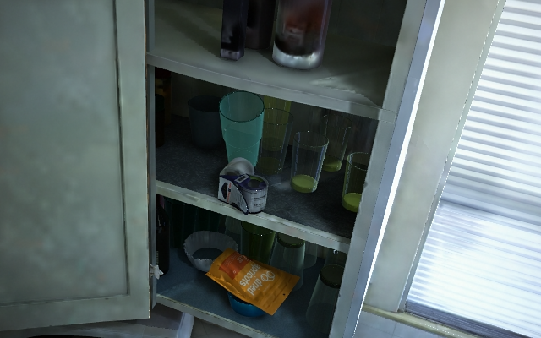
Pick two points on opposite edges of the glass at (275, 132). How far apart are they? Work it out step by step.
Physical span ≈ 14.2 cm
Opposite edges: (269, 174), (279, 109)
Span in the image = √((279 − 269)² + (174 − 109)²) = 66 px
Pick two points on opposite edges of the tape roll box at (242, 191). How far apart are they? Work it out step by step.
Physical span ≈ 7.4 cm
Opposite edges: (241, 212), (243, 174)
Span in the image = √((243 − 241)² + (212 − 174)²) = 38 px
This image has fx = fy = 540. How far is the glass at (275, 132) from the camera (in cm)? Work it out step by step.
Depth = focal length × physical span ÷ span in the image = 540 × 14.2 ÷ 66 = 116.2 cm
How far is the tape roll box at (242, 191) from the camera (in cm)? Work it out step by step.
Depth = focal length × physical span ÷ span in the image = 540 × 7.4 ÷ 38 = 105.2 cm
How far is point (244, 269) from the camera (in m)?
1.213
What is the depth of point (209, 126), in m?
1.177
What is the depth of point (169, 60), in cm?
89.2
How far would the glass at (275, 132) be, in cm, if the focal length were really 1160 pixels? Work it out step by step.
Depth = focal length × physical span ÷ span in the image = 1160 × 14.2 ÷ 66 = 249.6 cm
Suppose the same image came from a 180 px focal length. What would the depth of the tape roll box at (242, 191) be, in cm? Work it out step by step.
Depth = focal length × physical span ÷ span in the image = 180 × 7.4 ÷ 38 = 35.1 cm
